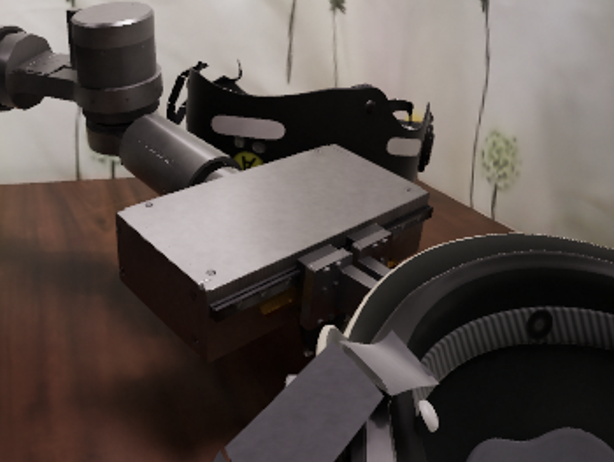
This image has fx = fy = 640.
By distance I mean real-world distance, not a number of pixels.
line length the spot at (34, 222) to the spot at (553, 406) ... 53.9 centimetres
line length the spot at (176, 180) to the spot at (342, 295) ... 13.5 centimetres
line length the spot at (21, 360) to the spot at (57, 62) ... 22.5 centimetres
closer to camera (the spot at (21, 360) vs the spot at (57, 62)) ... the spot at (21, 360)
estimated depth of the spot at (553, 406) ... 25.4 centimetres
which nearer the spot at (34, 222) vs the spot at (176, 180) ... the spot at (176, 180)
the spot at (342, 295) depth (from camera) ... 32.0 centimetres
